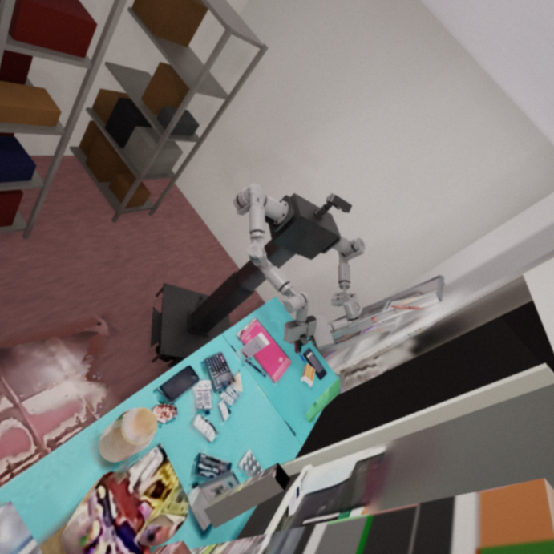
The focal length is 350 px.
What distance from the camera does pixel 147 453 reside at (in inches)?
44.43

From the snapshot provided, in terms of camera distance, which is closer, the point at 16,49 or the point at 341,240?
the point at 16,49

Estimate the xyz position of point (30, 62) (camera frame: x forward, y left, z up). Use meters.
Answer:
(1.663, 1.213, 1.058)

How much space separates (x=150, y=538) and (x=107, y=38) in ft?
6.33

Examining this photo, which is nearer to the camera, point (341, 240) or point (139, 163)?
point (341, 240)

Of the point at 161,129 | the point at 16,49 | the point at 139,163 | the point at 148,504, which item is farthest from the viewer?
the point at 139,163

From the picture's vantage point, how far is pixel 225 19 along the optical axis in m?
2.02

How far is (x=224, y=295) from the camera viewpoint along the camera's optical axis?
89.00 inches

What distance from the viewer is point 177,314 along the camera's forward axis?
2.50m

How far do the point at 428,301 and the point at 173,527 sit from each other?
1.40 m

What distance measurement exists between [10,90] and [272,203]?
135.3 centimetres

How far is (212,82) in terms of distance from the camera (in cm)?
247.5

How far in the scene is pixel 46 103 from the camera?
172.1 cm

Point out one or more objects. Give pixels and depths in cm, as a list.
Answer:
- black calculator [219, 369]: 147.3 cm
- jar [109, 442]: 99.5 cm
- curved green block [326, 396]: 159.3 cm

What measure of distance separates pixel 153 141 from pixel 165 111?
0.917 feet

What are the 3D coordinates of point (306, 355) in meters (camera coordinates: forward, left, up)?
(1.911, -0.163, -0.426)

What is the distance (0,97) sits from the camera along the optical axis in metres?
1.56

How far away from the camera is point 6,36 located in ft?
4.18
